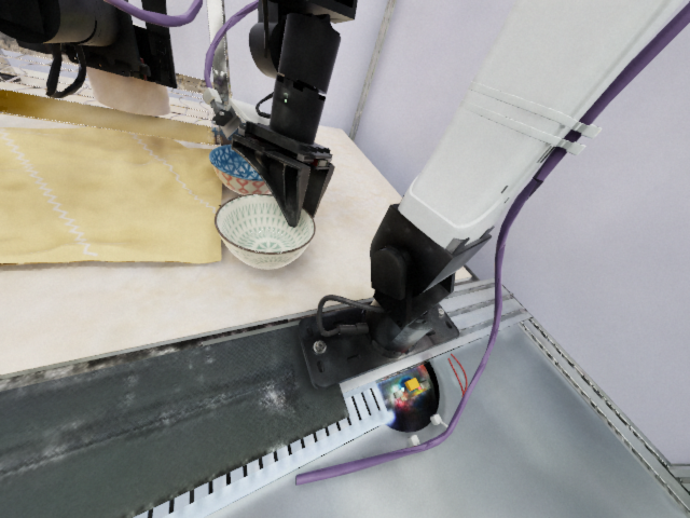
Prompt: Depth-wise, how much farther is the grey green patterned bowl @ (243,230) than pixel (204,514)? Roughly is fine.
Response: 6 in

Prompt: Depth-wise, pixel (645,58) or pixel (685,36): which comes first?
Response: Pixel (645,58)

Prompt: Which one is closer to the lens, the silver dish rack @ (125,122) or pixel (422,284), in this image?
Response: Pixel (422,284)

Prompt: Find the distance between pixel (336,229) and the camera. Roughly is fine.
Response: 16 in

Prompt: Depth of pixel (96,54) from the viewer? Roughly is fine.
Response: 10 in

